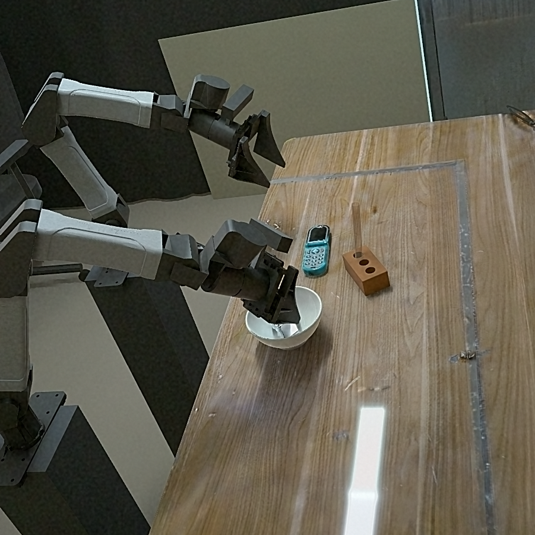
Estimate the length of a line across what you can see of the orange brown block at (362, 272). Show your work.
Physical size ~ 6.5 cm
Edges: (353, 280), (379, 260)
Size in the image = sqrt((379 - 353)**2 + (280 - 260)**2) = 33 px
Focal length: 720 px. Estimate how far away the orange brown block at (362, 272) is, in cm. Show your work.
Depth = focal length * physical size / size in the image = 720 * 6.5 / 33 = 141.8 cm
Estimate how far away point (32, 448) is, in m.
1.23
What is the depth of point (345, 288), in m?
1.40
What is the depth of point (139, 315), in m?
1.66
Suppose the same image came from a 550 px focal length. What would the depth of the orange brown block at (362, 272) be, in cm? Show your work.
Depth = focal length * physical size / size in the image = 550 * 6.5 / 33 = 108.3 cm
